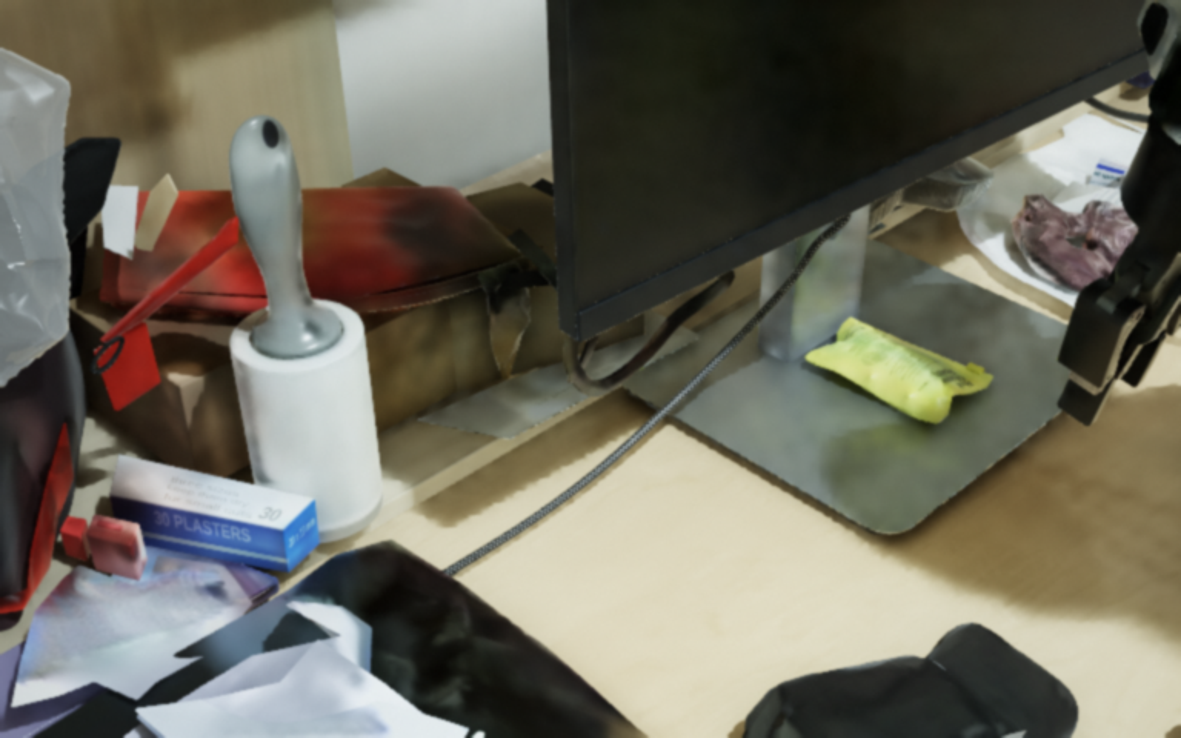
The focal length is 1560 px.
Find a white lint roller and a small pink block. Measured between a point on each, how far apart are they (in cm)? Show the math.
White lint roller: at (322, 446), depth ~ 78.6 cm
Small pink block: at (113, 535), depth ~ 78.3 cm
Gap across the image ~ 11.3 cm
Depth gap = 78.6 - 78.3 = 0.3 cm
Total distance = sqrt(gap across the image**2 + depth gap**2) = sqrt(11.3**2 + 0.3**2) = 11.3 cm
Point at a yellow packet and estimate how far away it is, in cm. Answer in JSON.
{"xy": [900, 372], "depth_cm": 92.5}
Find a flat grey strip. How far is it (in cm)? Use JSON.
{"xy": [529, 408], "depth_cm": 91.8}
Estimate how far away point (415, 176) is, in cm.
111.3
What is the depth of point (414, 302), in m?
0.865
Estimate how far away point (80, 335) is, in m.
0.897
